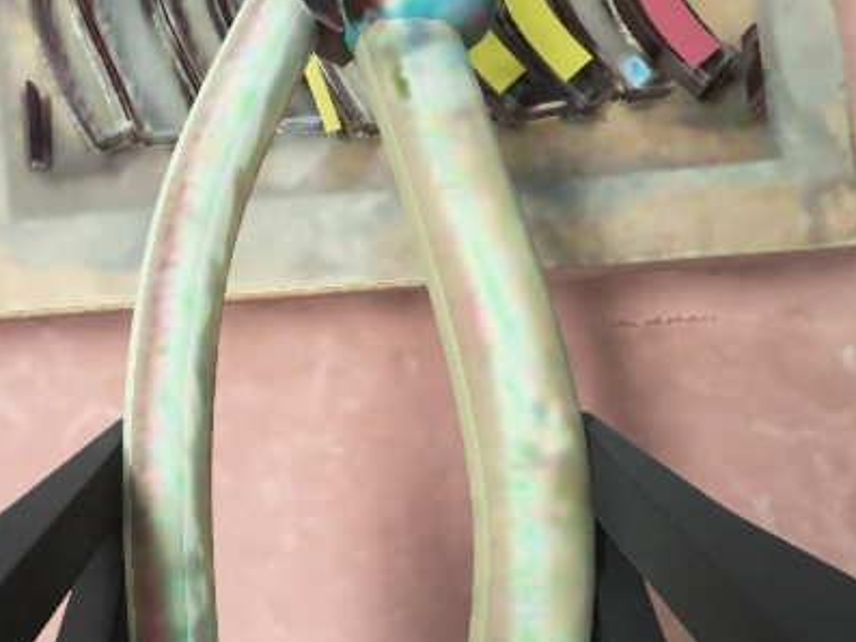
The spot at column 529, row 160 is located 4.4 in from the end effector's fingertips.
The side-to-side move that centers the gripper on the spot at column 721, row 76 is 3.6 in right.
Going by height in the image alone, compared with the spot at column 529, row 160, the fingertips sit lower.
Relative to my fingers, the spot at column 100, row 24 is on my left.
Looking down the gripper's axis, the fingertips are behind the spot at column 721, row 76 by 4.4 in.
